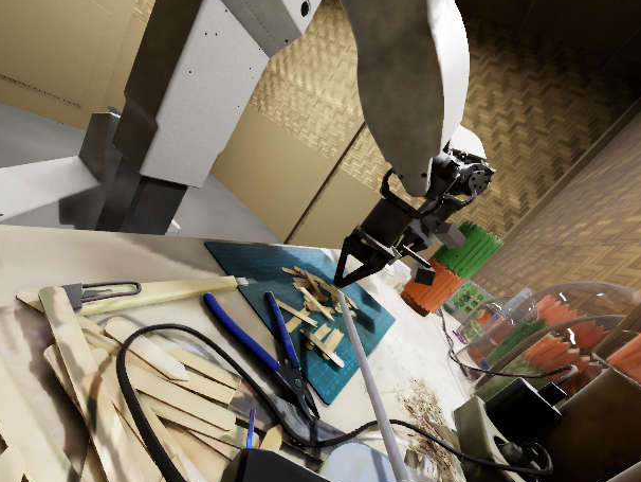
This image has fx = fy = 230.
the depth at the yellow craft knife near <116, 296>?
Answer: 15.3 cm
depth from camera for the blue pliers near <299, 390>
Answer: 17.8 cm
In terms of distance to the camera, which is greater: the surface at <151, 83> or the surface at <533, 207>?
Answer: the surface at <533, 207>
10 cm — is the surface at <405, 153> closer than that to the camera? (Y/N)
Answer: N
what depth is the surface at <274, 293> at
Answer: 28.2 cm
